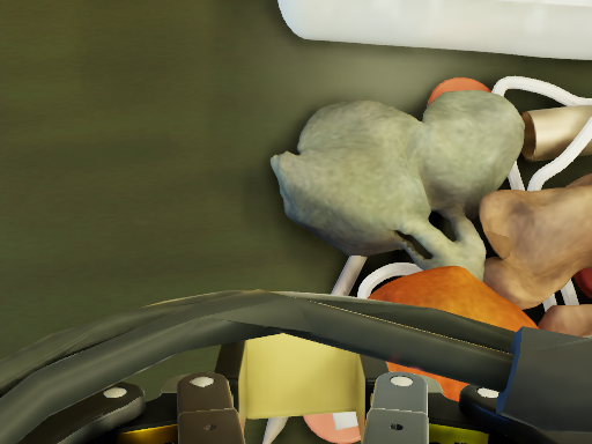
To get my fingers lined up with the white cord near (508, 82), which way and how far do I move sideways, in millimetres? Right: 109 millimetres.
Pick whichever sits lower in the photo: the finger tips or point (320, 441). Point (320, 441).
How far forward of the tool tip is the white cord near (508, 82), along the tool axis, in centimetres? 17.5 centimetres.
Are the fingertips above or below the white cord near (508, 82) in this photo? Below.
